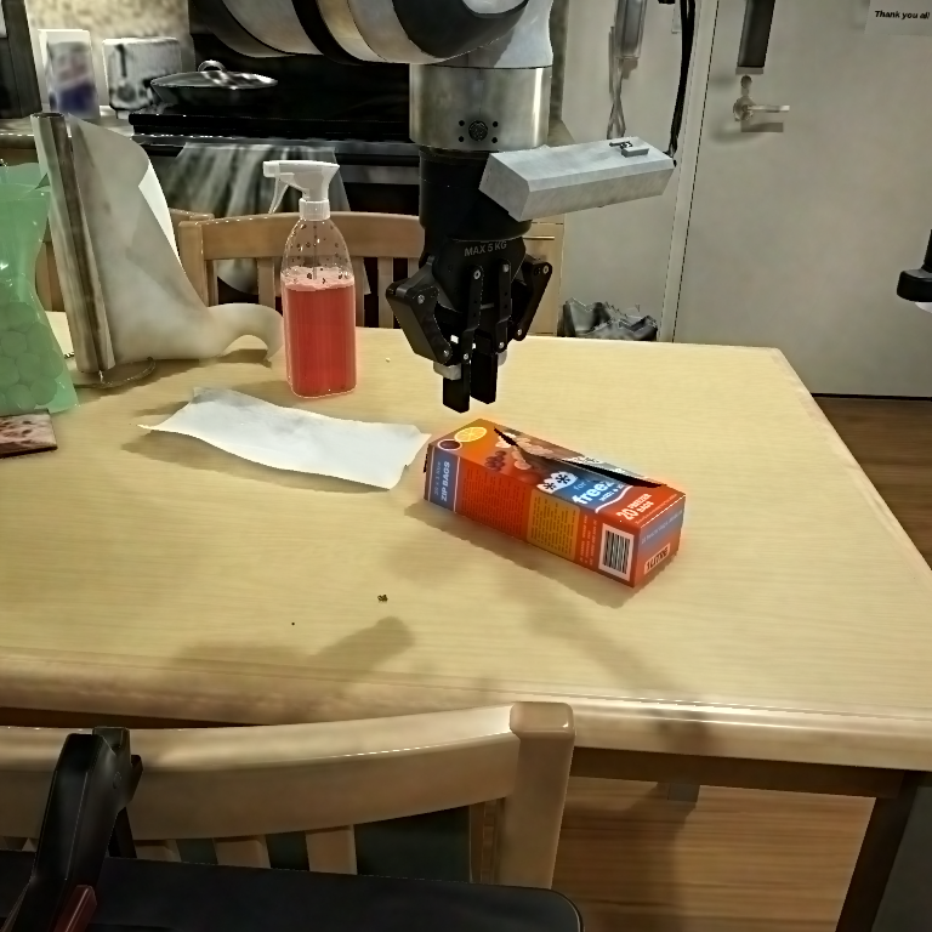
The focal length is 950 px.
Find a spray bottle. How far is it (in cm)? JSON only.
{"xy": [319, 322], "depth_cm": 101.9}
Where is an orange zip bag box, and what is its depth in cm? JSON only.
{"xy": [570, 521], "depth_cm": 75.5}
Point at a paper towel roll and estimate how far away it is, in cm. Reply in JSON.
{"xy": [109, 305], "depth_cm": 109.8}
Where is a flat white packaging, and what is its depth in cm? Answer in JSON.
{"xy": [302, 442], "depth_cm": 95.4}
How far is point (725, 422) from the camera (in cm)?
103.3
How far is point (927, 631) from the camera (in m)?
0.70
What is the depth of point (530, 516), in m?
0.78
